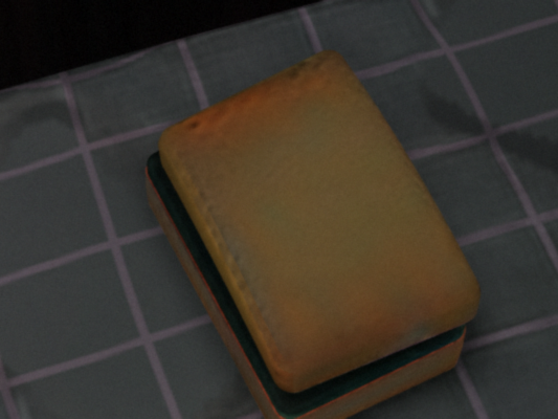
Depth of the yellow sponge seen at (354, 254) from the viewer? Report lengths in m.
~0.511 meters.
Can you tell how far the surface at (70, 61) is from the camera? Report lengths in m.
~0.847 meters.
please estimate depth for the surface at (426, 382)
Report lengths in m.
~0.553 meters.
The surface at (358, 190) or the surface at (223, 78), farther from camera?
The surface at (223, 78).
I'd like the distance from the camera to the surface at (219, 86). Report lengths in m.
~0.607 meters.
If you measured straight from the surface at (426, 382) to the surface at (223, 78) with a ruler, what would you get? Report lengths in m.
~0.136 meters.
